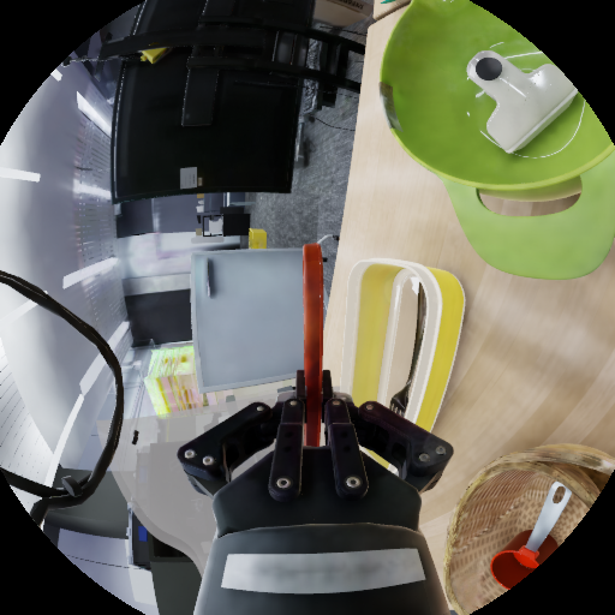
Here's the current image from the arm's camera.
<question>what's the forward distance to the yellow plastic container at (x=369, y=327) from the fingertips along the gripper's pointing direction</question>
<answer>Approx. 108 mm.</answer>
<question>Which way and how far, horizontally and vertically, to line the fingers up with the yellow plastic container at (x=369, y=327)?</question>
<answer>Right: 69 mm, then up: 3 mm.</answer>
